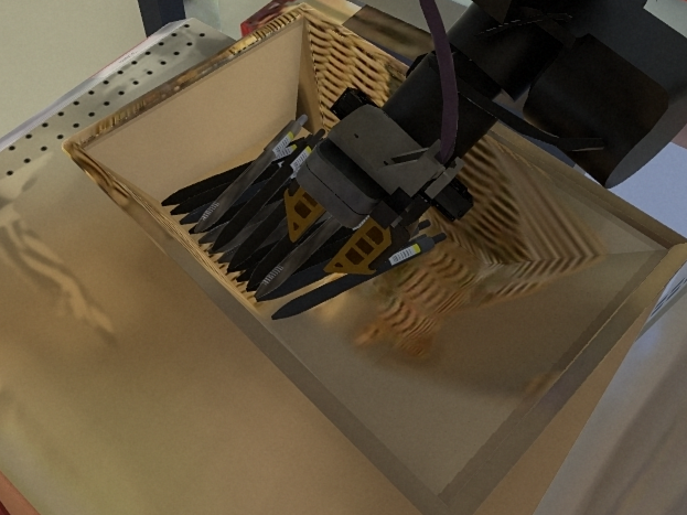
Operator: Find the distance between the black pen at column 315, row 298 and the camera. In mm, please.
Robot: 424 mm.
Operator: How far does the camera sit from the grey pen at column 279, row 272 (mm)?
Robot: 421 mm.
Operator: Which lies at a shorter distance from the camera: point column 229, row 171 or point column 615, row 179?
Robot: Point column 615, row 179.
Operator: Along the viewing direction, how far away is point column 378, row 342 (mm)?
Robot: 420 mm.
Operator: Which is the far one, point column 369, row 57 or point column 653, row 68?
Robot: Point column 369, row 57.
